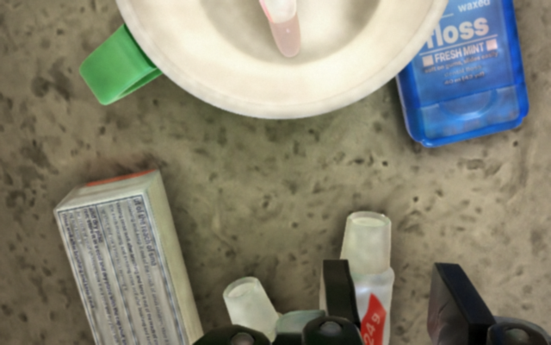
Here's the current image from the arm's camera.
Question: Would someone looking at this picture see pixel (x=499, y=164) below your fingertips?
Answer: No.

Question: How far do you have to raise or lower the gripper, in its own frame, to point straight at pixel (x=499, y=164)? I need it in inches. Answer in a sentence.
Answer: The gripper's vertical error to pixel (x=499, y=164), expressed in its own frame, is 0.9 in up.

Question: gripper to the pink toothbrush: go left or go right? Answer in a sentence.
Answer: From the hand's current position, the pink toothbrush is to the left.

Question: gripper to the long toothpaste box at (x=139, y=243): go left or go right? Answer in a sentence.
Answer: From the hand's current position, the long toothpaste box at (x=139, y=243) is to the left.

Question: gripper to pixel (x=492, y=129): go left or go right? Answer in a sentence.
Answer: From the hand's current position, pixel (x=492, y=129) is to the right.

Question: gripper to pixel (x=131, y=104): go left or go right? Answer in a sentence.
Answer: From the hand's current position, pixel (x=131, y=104) is to the left.

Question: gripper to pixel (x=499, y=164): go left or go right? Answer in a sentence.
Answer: From the hand's current position, pixel (x=499, y=164) is to the right.

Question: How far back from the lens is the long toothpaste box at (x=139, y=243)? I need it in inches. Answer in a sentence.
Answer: The depth of the long toothpaste box at (x=139, y=243) is 8.1 in.

